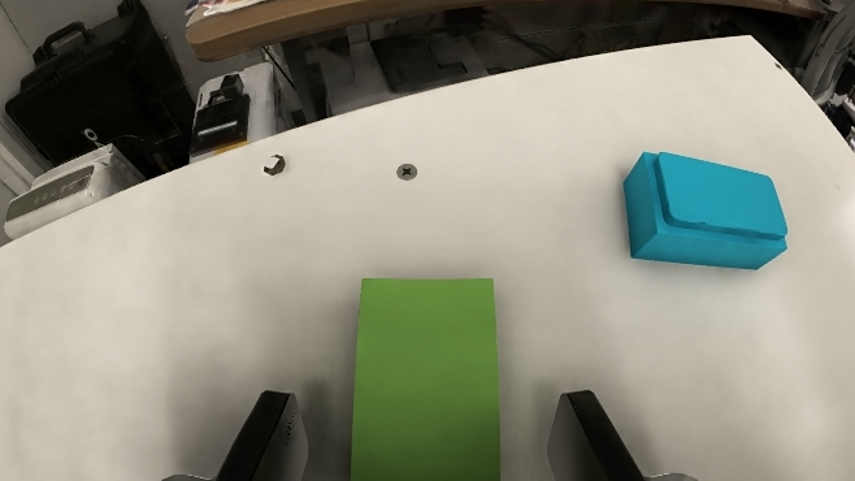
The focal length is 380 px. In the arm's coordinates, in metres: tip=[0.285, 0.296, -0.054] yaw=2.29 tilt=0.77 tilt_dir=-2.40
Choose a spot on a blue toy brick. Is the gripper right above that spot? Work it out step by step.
Blue toy brick: pixel (742, 228)
Going straight down, the gripper lands at: (427, 413)
Error right in the image ~ 0.104 m
Error up in the image ~ 0.041 m
Image right, in the arm's axes = (cos(yaw), sin(yaw)) = (cos(2.29), sin(2.29)) = (-0.659, 0.752)
Image up, in the arm's axes = (-sin(yaw), cos(yaw)) = (-0.752, -0.659)
Move = error right * image right + error up * image up = 0.104 * (-0.659, 0.752) + 0.041 * (-0.752, -0.659) = (-0.099, 0.051) m
Goal = tip + move = (0.285, 0.296) + (-0.099, 0.051) = (0.186, 0.347) m
Length of the move = sqrt((-0.099)**2 + 0.051**2) = 0.111 m
Lined up (within 0.02 m)? 0.111 >= 0.02, so no
